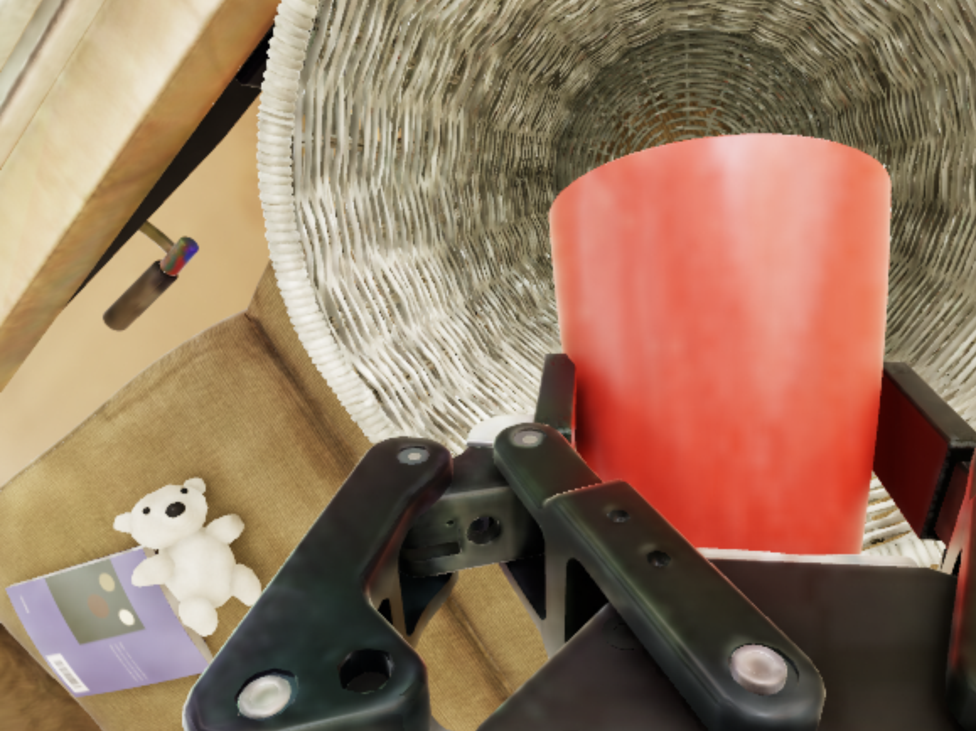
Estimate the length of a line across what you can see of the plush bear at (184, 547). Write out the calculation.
Real span ~ 12.1 cm
Endpoints: (148, 495), (223, 604)
Apparent span = sqrt((223 - 148)**2 + (604 - 495)**2) = 132 px
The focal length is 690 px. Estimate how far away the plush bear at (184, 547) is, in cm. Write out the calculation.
Distance from the camera = focal length * real span / apparent span = 690 * 12.1 / 132 = 63.2 cm
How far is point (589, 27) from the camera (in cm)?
36.6
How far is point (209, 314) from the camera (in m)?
1.180
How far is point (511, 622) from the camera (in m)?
0.633
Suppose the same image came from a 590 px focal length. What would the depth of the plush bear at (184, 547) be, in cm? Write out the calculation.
Distance from the camera = focal length * real span / apparent span = 590 * 12.1 / 132 = 54.1 cm
